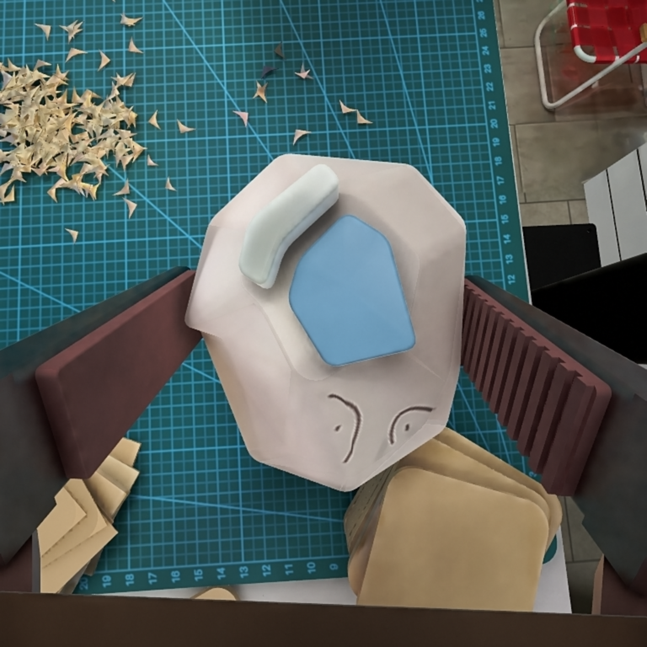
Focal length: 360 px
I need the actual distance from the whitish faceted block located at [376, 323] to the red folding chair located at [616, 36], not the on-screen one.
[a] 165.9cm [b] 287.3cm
a
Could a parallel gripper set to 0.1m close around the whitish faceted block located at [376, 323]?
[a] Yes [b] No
a
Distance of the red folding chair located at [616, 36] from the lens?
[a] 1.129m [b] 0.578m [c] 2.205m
a
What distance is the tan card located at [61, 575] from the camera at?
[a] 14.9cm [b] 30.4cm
a
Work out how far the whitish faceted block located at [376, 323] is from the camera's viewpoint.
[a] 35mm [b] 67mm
b
